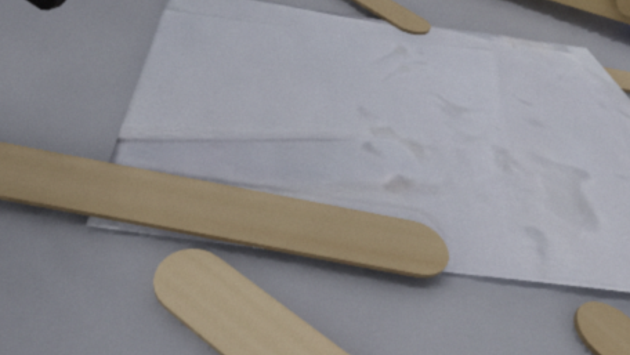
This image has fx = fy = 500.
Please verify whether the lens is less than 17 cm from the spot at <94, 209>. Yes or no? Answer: Yes
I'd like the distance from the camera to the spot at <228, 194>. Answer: About 14.1 cm.
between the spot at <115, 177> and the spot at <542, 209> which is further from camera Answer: The spot at <542, 209> lies farther out.
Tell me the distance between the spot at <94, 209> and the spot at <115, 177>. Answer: It's about 1.3 cm.
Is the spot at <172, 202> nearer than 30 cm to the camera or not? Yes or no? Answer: Yes
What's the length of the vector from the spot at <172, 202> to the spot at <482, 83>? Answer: About 14.8 cm, straight-line.
